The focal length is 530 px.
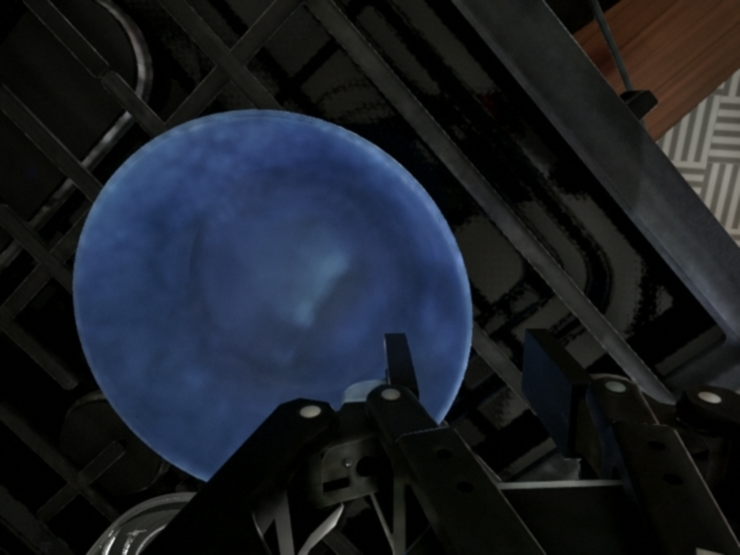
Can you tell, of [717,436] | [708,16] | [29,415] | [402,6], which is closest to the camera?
[717,436]

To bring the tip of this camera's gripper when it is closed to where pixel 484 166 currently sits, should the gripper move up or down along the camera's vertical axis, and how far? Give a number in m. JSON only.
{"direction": "up", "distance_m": 0.091}

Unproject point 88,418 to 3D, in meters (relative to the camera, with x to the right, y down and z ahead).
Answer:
(-0.193, 0.097, 0.362)

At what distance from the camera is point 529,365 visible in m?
0.16

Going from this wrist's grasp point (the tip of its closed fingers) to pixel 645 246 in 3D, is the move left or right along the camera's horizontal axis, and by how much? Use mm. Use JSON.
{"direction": "right", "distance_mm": 125}

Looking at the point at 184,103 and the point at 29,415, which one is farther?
the point at 29,415

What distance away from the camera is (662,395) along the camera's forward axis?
0.918 ft

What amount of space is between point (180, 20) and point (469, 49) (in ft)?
0.48

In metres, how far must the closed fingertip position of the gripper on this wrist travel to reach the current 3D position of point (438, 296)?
0.08

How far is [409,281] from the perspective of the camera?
270 millimetres

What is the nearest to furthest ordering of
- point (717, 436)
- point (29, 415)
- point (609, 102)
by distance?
point (717, 436)
point (609, 102)
point (29, 415)

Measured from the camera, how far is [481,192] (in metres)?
0.26

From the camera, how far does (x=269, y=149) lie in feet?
0.81

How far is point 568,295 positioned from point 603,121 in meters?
0.09

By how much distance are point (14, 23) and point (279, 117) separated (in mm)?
244

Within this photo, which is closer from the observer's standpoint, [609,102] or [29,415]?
[609,102]

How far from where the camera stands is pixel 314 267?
0.28 meters

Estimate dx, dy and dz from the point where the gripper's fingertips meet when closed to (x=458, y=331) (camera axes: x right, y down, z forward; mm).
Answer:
(8, -2, 59)

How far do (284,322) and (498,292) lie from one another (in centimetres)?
14.0

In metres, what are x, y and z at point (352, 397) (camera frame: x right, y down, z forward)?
(-0.004, 0.030, 0.132)

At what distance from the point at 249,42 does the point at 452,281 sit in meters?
0.15

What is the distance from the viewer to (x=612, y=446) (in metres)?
0.10

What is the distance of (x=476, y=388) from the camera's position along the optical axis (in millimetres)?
341

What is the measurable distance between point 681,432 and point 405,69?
24.1cm

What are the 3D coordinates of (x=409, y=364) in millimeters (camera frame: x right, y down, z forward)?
(11, 24, 142)

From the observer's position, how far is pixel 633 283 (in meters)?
0.30
